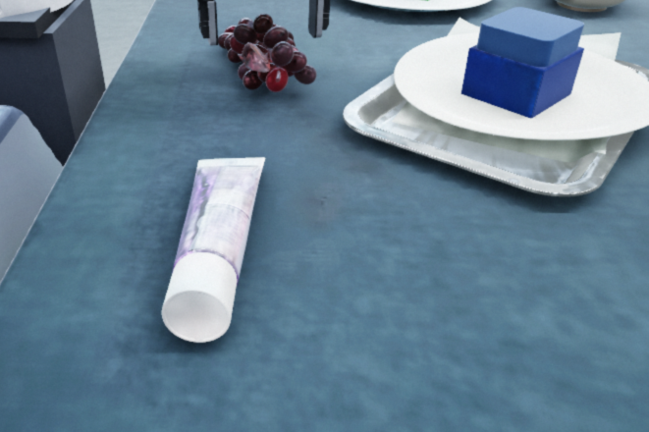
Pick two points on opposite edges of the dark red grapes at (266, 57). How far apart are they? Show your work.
Real span ~ 5.6 cm
Edge pixels: (238, 75), (293, 40)
Span in the image = sqrt((293 - 238)**2 + (75 - 40)**2) = 65 px
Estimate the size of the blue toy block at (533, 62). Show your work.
Real span ~ 8.6 cm
Edge pixels: (474, 45), (576, 75)
Span in the image = sqrt((576 - 474)**2 + (75 - 45)**2) = 106 px
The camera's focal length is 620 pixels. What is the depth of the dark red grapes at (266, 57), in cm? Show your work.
Distance from the camera = focal length * real span / span in the image = 620 * 5.6 / 65 = 53.4 cm
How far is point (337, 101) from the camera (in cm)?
52.6
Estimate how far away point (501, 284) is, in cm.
34.3
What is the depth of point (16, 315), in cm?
32.4
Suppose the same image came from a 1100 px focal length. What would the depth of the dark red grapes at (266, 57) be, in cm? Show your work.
Distance from the camera = focal length * real span / span in the image = 1100 * 5.6 / 65 = 94.8 cm
